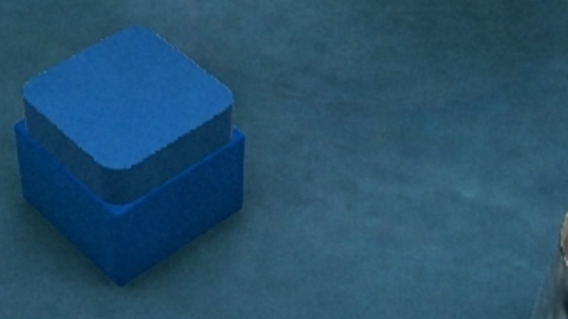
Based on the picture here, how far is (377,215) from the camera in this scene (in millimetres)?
548

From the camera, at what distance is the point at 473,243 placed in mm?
539

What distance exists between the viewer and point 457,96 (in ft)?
1.96

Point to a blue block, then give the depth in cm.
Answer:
(146, 178), 49.0 cm

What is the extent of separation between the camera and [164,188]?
499 millimetres

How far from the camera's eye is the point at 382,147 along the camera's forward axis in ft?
1.88

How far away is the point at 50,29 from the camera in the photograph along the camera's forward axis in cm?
62.0

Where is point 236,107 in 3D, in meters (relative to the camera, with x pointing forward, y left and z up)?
(0.588, 0.020, 0.022)

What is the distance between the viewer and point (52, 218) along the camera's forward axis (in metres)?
0.53

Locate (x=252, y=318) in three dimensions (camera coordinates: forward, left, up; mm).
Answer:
(510, 11, -58)

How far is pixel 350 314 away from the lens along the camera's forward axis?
20.18 inches

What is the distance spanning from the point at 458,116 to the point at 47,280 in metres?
0.19

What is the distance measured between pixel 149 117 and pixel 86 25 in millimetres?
140

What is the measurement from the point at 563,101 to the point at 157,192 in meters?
0.20
